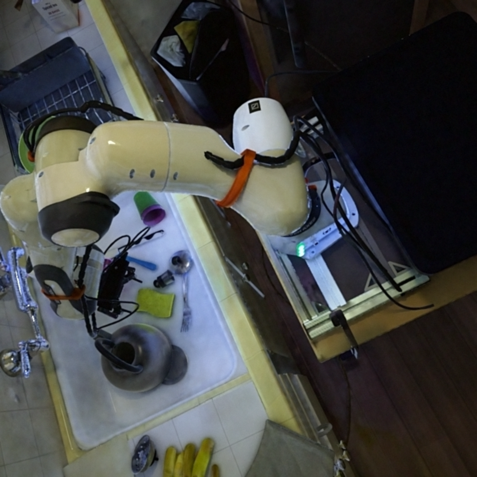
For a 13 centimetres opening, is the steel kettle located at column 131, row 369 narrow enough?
no
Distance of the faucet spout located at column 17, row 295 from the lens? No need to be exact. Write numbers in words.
one hundred six centimetres
